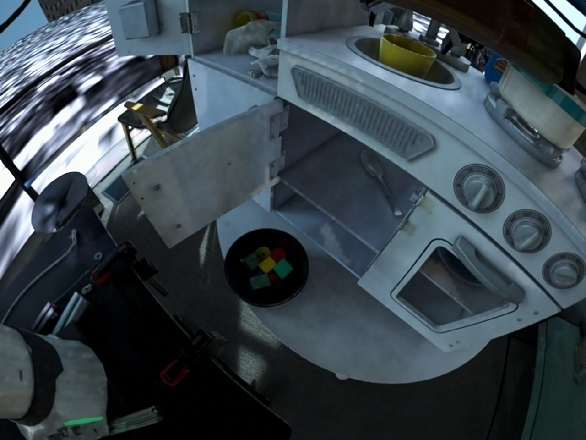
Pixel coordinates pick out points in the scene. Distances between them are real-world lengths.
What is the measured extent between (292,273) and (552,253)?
0.471 metres

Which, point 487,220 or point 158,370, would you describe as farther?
point 158,370

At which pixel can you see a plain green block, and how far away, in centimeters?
(285, 268), 53.7 centimeters

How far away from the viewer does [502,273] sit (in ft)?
0.798

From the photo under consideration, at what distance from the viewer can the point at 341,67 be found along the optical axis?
0.242 metres

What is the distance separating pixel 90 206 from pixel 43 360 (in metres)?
1.622

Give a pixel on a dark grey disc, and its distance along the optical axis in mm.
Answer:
(50,206), 1031 mm

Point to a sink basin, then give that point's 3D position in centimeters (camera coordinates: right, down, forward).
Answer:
(436, 71), at (21.6, -22.3, 30.5)

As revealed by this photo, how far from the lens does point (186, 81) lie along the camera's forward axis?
1024 millimetres

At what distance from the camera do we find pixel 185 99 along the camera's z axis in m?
1.160

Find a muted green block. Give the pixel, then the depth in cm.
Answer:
(262,287), 50.4 cm

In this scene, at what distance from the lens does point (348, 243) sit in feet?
1.806

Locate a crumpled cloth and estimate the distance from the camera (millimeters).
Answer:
[254, 37], 410 millimeters

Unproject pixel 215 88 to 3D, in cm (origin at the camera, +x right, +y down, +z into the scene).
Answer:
(-14.5, -24.6, 43.0)

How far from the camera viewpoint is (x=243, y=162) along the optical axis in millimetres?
385

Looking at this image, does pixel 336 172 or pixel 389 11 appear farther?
pixel 389 11

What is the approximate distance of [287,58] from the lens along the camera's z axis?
11.24 inches

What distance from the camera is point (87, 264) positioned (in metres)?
0.389

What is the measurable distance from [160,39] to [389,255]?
61.7cm

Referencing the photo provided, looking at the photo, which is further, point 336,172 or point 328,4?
point 336,172

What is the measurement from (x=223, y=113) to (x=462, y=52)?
17.40 inches

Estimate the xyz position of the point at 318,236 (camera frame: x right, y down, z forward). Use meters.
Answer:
(0.054, 0.036, 0.554)
